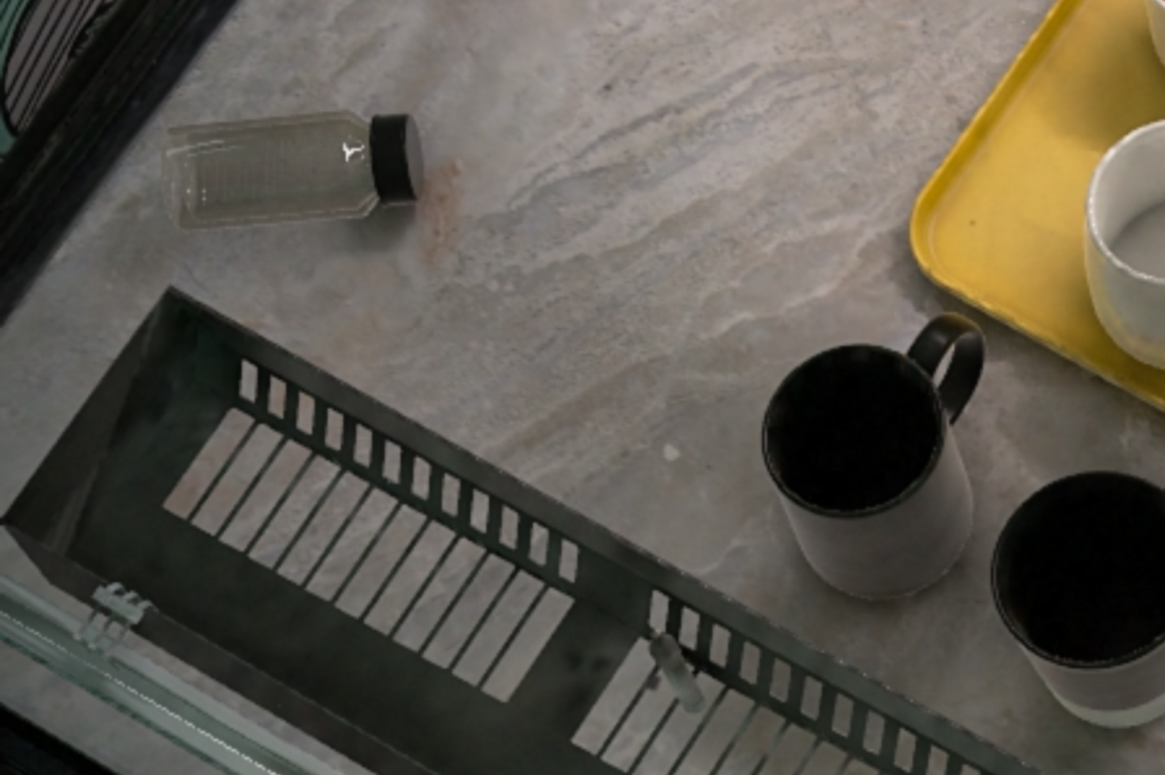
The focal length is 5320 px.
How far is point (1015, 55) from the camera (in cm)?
245.5
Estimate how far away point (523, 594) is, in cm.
236.9
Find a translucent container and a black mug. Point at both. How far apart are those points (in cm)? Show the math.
Translucent container: at (232, 178), depth ≈ 242.8 cm
Black mug: at (882, 524), depth ≈ 226.8 cm
Gap across the image ≈ 33.5 cm
Depth gap = 242.8 − 226.8 = 16.0 cm
Total distance = √(gap across the image² + depth gap²) = √(33.5² + 16.0²) = 37.1 cm
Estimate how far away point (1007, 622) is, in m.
2.222
